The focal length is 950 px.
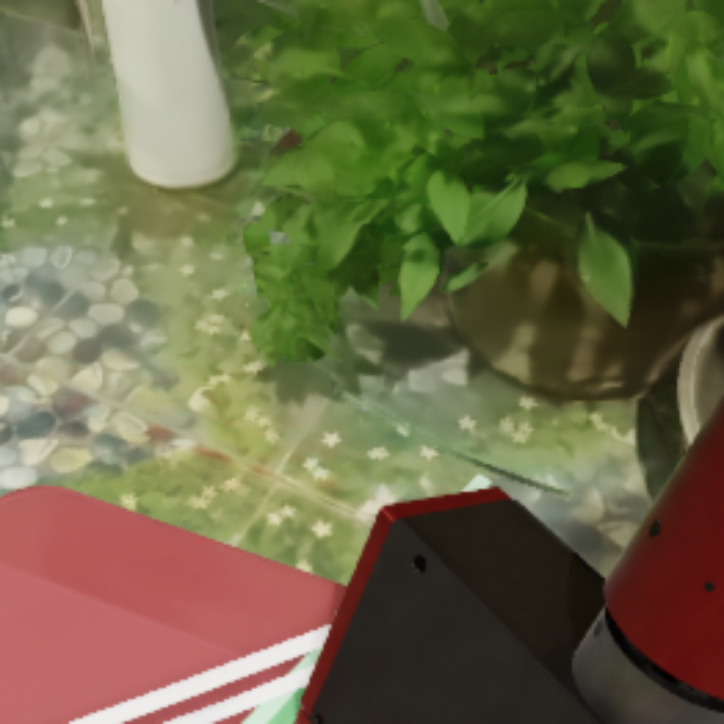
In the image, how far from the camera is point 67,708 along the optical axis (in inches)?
15.18

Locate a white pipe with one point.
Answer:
(192, 139)

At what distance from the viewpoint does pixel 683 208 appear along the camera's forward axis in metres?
1.104

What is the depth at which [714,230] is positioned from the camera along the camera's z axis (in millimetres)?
1088

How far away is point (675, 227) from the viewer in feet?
3.544

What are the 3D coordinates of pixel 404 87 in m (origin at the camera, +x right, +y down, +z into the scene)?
(0.031, -0.229, 0.919)

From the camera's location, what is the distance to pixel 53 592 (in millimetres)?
427

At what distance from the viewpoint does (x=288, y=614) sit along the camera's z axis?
0.430m

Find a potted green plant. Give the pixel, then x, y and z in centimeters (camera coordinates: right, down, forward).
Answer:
[576, 200], at (21.5, -15.5, 109.3)

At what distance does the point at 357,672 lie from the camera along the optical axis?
251 mm

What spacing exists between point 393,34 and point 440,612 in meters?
0.791

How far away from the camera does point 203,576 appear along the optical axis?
44.1 centimetres

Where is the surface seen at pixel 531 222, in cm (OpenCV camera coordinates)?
(15.8, -12.3, 100.4)
